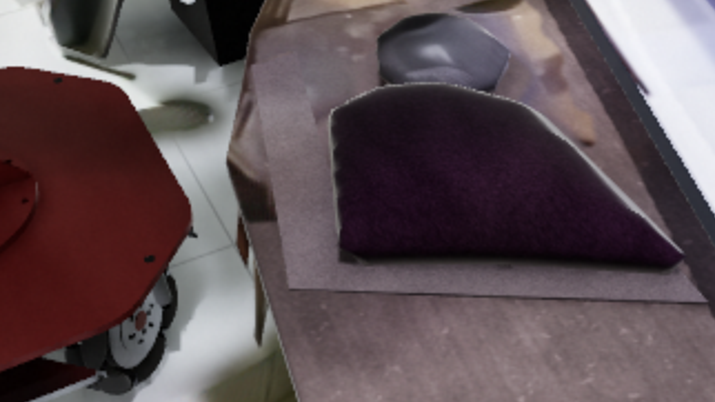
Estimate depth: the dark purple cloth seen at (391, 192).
~593mm
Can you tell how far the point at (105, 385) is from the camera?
~1205mm
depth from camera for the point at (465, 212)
~578mm
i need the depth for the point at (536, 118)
~648mm
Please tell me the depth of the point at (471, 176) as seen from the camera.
~594mm
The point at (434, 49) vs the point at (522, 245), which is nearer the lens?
the point at (522, 245)
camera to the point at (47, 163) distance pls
~1307mm
